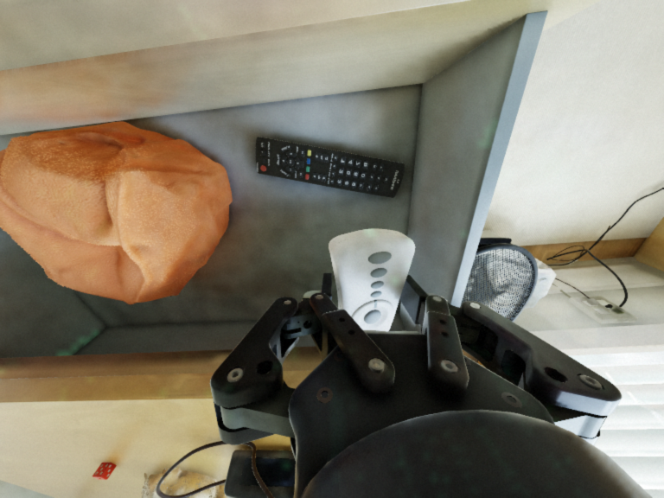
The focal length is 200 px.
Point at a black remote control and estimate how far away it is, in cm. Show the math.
Position in the image: (290, 165)
Edge pixels: (255, 154), (401, 181)
Size in the image = √((401 − 255)² + (181 − 154)²) = 148 px
Physical size ≈ 21.0 cm
Depth = focal length × physical size ÷ size in the image = 200 × 21.0 ÷ 148 = 28.4 cm
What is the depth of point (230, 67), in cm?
14.1
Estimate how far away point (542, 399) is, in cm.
7.1
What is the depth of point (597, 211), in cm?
84.0
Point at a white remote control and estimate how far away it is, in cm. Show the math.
Position in the image: (365, 277)
Edge pixels: (335, 280), (405, 280)
Size in the image = 405 − 335 = 70 px
Physical size ≈ 5.2 cm
Depth = focal length × physical size ÷ size in the image = 200 × 5.2 ÷ 70 = 14.9 cm
